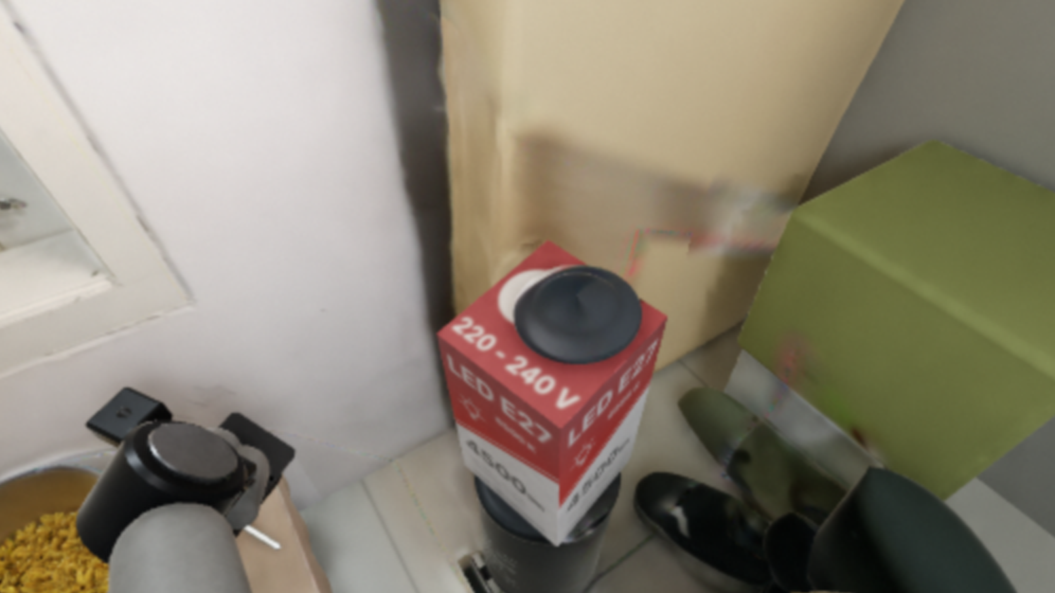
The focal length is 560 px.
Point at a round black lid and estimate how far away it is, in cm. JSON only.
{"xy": [600, 299], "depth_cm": 45.0}
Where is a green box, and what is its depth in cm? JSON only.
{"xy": [867, 310], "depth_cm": 60.3}
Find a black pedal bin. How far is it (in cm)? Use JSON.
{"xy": [509, 543], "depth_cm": 63.4}
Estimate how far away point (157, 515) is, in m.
0.263
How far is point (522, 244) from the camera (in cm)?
57.6
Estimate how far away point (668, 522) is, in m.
0.793
